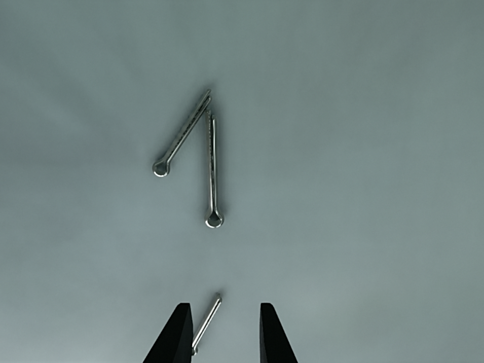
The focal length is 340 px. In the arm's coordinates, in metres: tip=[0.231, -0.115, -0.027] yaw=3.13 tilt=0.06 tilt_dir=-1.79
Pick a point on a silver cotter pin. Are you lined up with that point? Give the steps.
Silver cotter pin: at (214, 174)
Spot straight below the gripper: (229, 210)
Offset right in the image ≈ -0.005 m
Offset up in the image ≈ 0.021 m
Image right, in the arm's axes = (cos(yaw), sin(yaw)) = (cos(3.13), sin(3.13)) = (-1.000, 0.012)
Image up, in the arm's axes = (-sin(yaw), cos(yaw)) = (-0.012, -1.000)
Move = offset right × image right + offset up × image up = -0.005 × (-1.000, 0.012) + 0.021 × (-0.012, -1.000) = (0.005, -0.021) m
New position = tip + move = (0.231, -0.115) + (0.005, -0.021) = (0.236, -0.136) m
Length of the move = √(0.005² + (-0.021)²) = 0.022 m
Lined up (within 0.02 m)? 0.022 ≥ 0.02, so no
